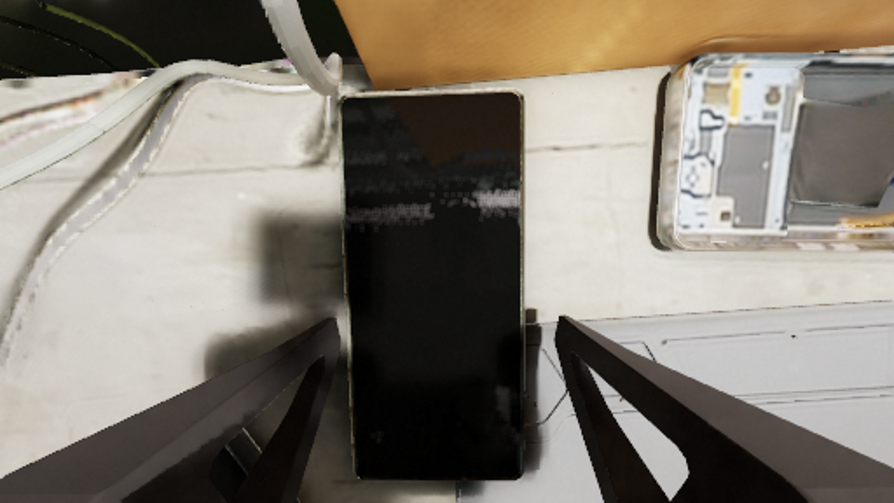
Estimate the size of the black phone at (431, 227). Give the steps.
Real size ~ 16.6 cm
Opposite edges: (431, 91), (431, 480)
Size in the image = 480 - 91 = 389 px
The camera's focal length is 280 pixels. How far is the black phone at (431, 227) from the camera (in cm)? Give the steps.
Depth = focal length * real size / size in the image = 280 * 16.6 / 389 = 11.9 cm
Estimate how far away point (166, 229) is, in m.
0.13
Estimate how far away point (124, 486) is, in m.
0.04
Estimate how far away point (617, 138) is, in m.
0.13
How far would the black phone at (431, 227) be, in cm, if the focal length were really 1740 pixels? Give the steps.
Depth = focal length * real size / size in the image = 1740 * 16.6 / 389 = 74.3 cm
